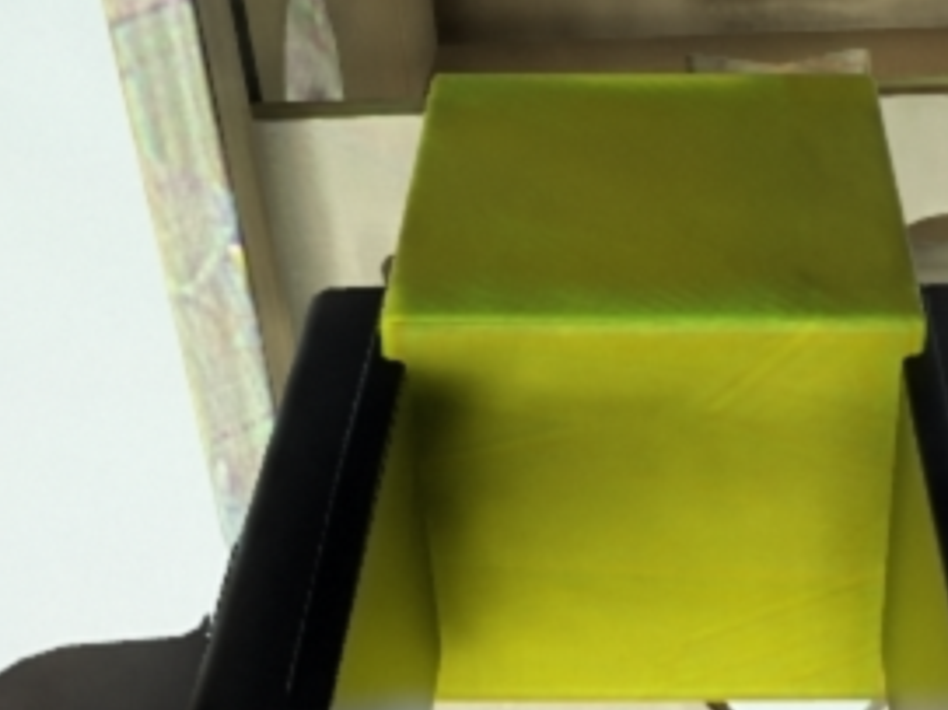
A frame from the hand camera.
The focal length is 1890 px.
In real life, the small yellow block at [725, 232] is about 39 mm long.
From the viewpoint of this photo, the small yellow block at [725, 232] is 108 mm away.
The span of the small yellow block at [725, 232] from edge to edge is 27 mm.
